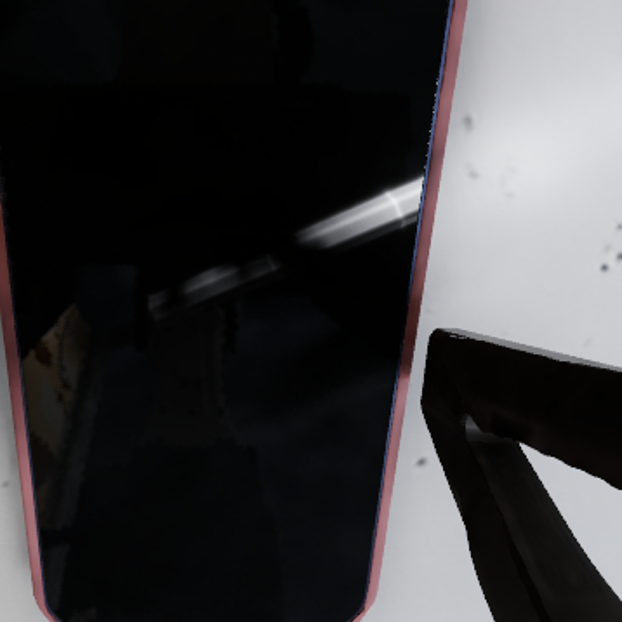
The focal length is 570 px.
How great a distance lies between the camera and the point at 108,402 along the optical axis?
106 mm

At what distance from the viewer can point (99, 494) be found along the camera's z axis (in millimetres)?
116

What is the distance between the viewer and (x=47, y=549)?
4.73 inches

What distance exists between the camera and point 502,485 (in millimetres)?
93

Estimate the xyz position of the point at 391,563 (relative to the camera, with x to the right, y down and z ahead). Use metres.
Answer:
(0.016, 0.057, 0.156)

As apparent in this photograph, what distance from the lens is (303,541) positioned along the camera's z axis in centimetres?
13.1

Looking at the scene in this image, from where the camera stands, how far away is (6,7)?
6.9 centimetres

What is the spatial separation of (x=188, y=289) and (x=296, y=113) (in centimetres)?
3.5

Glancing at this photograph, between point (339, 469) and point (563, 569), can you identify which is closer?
point (563, 569)

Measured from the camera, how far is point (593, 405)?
7.0cm

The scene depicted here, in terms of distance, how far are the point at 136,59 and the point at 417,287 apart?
0.201 feet

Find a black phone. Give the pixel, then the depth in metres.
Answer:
(245, 490), 0.122 metres

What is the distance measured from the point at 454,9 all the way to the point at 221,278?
0.06 metres

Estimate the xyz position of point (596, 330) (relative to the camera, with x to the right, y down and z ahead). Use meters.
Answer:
(0.055, 0.002, 0.135)

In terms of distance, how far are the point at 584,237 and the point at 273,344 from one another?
64 millimetres

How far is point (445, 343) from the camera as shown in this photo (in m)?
0.10
